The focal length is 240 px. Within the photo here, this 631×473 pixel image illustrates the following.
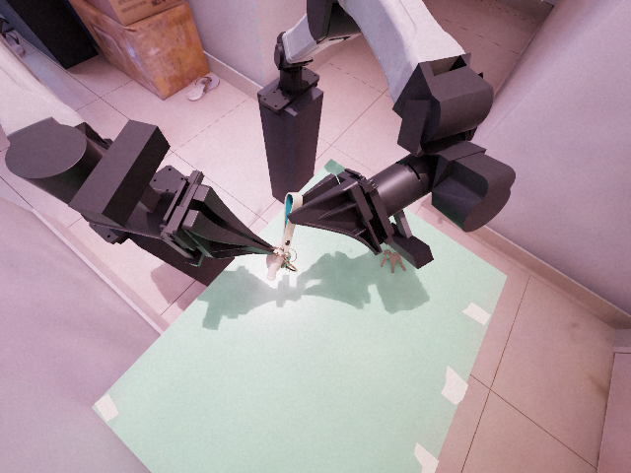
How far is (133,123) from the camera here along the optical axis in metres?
0.206

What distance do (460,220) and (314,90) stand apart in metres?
0.645

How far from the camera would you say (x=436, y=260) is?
20.58 inches

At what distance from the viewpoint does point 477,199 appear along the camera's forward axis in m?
0.228

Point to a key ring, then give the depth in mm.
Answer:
(276, 265), 341 mm

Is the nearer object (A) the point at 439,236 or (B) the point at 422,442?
(B) the point at 422,442

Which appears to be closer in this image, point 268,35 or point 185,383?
point 185,383

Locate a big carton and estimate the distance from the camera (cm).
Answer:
[149, 42], 116.1 cm

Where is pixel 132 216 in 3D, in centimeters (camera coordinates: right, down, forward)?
(-19.6, -2.2, 25.2)

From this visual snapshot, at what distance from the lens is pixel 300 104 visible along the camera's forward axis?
0.677 m

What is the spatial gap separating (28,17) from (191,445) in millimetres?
2062

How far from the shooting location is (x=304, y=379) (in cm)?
41.0

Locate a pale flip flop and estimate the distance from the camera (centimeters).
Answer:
[211,83], 144.9 centimeters

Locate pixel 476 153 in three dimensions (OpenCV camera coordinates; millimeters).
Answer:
(169, -87, 246)

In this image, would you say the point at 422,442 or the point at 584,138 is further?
the point at 584,138

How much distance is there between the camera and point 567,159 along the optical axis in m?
0.736

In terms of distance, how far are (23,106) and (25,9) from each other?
176.3 cm

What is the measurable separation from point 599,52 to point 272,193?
42.97 inches

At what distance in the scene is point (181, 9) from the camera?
1.188 m

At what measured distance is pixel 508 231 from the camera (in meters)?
1.049
